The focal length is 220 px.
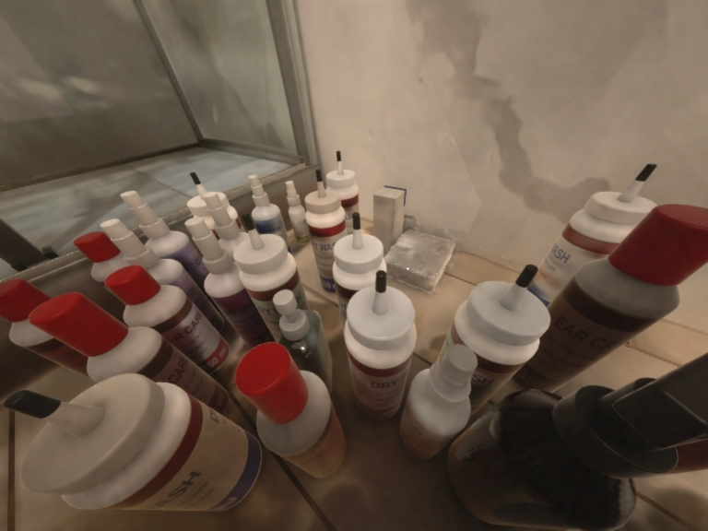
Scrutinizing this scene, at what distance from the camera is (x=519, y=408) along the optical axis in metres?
0.11

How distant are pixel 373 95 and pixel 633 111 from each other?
1.049 ft

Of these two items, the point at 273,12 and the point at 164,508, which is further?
the point at 273,12

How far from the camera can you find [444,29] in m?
0.27

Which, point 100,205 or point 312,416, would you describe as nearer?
point 312,416

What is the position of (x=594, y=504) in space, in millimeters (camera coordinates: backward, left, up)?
(-83, -92, -92)

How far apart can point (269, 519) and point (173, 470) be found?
115 millimetres

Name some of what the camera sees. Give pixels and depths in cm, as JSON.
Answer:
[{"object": "dark bottle", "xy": [514, 436], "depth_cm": 10.2}, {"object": "white squeeze bottle", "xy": [374, 401], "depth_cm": 18.0}]

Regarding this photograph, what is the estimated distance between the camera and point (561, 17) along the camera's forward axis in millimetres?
218

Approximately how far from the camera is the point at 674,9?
0.605ft

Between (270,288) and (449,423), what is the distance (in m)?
0.16

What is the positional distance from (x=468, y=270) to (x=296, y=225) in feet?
1.08

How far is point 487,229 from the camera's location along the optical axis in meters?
0.38

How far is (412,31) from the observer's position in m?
0.29

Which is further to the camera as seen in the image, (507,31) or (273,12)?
(273,12)

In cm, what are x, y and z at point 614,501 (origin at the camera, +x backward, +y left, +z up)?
(-8.2, -9.9, -9.0)

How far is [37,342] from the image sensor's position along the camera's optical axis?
0.18 m

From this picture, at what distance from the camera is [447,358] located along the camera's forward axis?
107 millimetres
